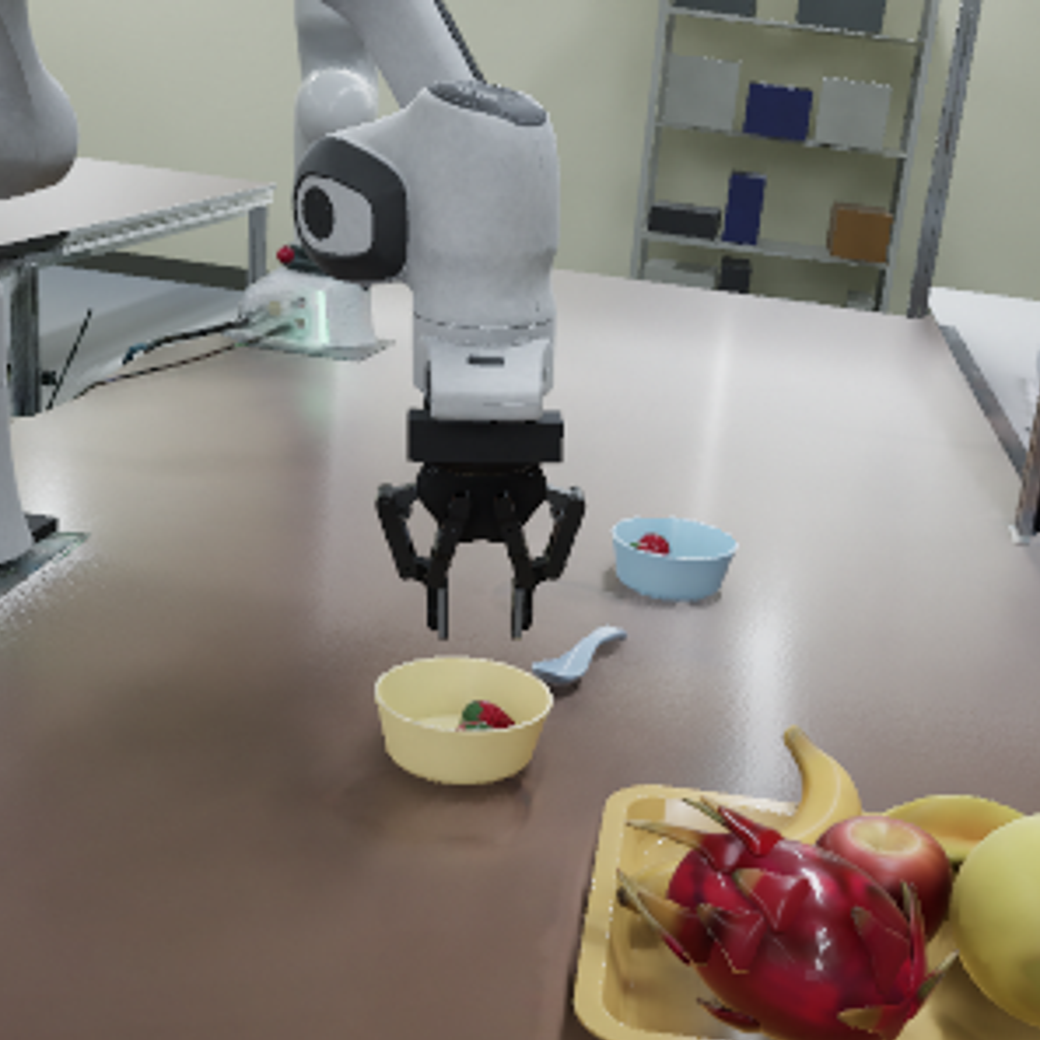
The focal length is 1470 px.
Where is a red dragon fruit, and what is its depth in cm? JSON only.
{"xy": [842, 982], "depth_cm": 69.8}
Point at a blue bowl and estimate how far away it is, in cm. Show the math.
Position in the image: (691, 565)
Edges: (616, 560), (731, 560)
Size in pixels = 731 − 616 = 115 px
True size ≈ 10.5 cm
Distance = focal length × true size ÷ size in pixels = 1470 × 10.5 ÷ 115 = 134.2 cm
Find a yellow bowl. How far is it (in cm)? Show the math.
Position in the image: (432, 751)
Edges: (382, 721), (542, 721)
Size in pixels = 542 − 382 = 160 px
True size ≈ 10.4 cm
Distance = focal length × true size ÷ size in pixels = 1470 × 10.4 ÷ 160 = 95.5 cm
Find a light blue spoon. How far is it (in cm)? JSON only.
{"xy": [558, 670], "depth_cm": 115.0}
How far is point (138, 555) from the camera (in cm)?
128.9
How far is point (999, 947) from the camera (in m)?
0.74
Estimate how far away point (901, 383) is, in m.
2.44
